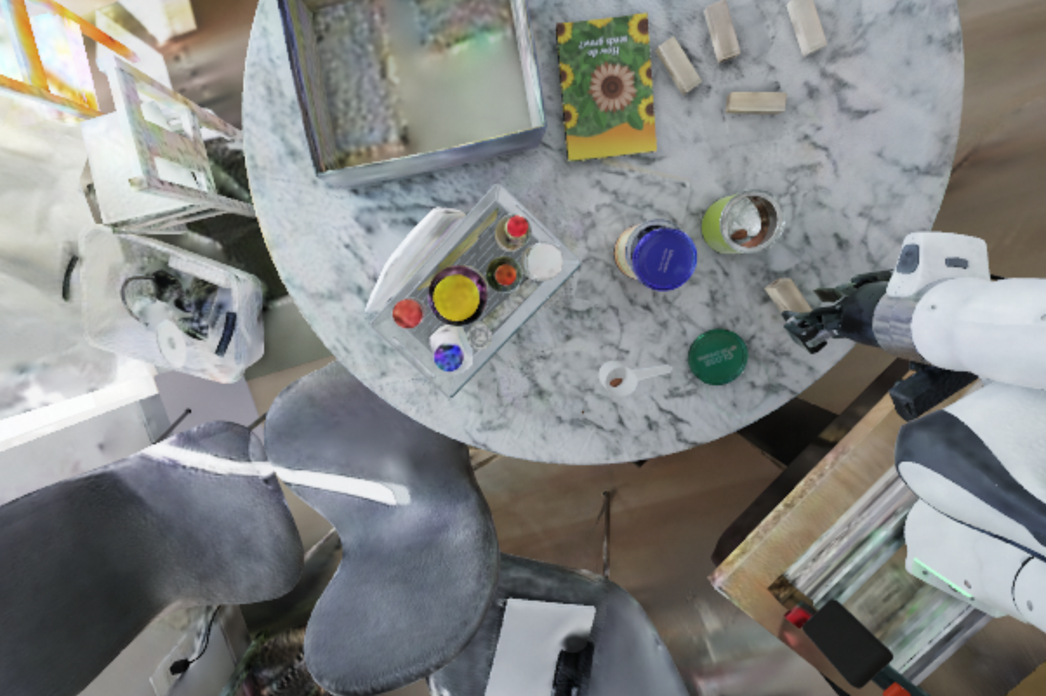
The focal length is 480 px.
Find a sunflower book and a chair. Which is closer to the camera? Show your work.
Sunflower book: at (593, 77), depth ≈ 68.8 cm
Chair: at (405, 552), depth ≈ 104.5 cm
Comparison: 68.8 < 104.5
Closer to the camera: sunflower book
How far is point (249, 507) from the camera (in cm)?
112.3
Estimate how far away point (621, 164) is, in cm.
71.2
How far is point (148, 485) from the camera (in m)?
1.139
